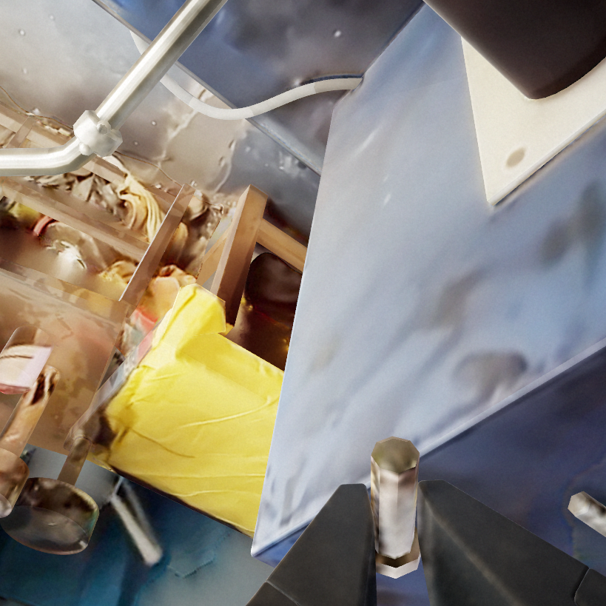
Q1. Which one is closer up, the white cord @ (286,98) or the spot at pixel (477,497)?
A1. the spot at pixel (477,497)

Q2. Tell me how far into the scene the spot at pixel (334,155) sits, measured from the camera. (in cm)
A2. 30.9 cm

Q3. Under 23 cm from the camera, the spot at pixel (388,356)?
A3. yes

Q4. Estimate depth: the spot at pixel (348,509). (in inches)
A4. 3.6 in

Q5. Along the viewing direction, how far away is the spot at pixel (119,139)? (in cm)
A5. 16.8 cm

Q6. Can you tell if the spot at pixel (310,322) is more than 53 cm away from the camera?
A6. no

